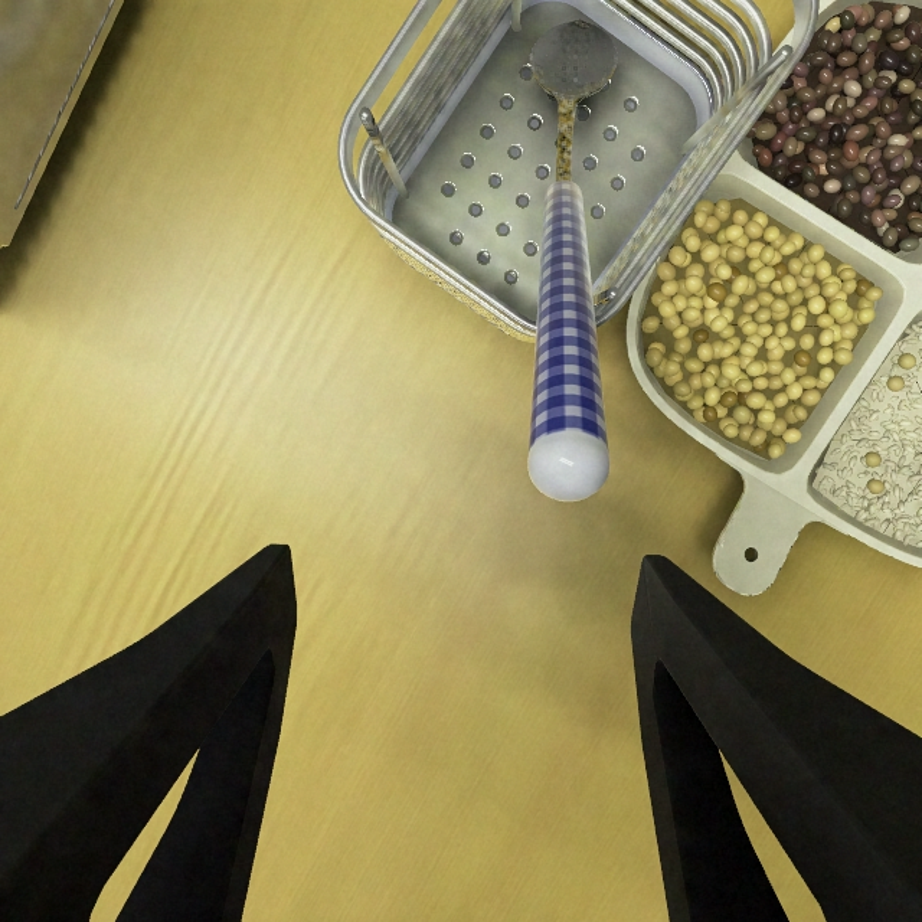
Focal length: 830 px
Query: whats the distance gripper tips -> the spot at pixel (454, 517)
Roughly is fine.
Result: 18 cm
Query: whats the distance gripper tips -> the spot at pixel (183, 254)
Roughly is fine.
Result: 22 cm
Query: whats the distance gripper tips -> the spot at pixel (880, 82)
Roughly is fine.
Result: 24 cm
